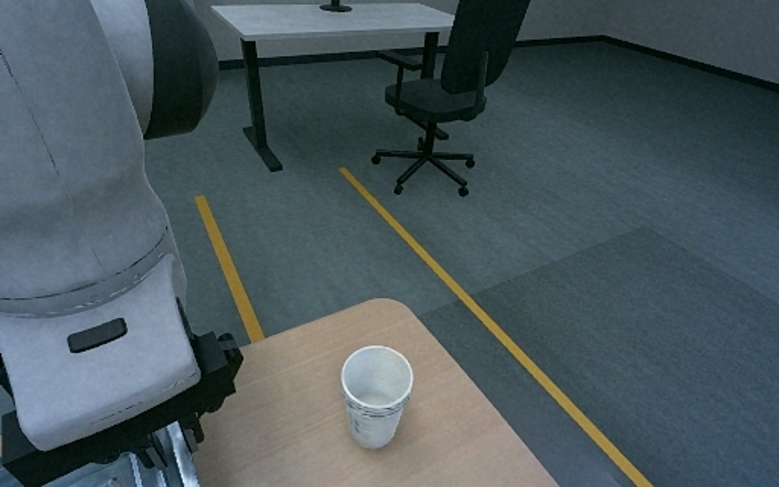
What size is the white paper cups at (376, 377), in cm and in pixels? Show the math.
Actual size: about 7.5 cm
Endpoints: (340, 377), (413, 377)
Size in pixels = 413 - 340 = 73 px
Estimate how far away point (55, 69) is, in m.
0.14
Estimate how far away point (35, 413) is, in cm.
16.1
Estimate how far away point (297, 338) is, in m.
0.58
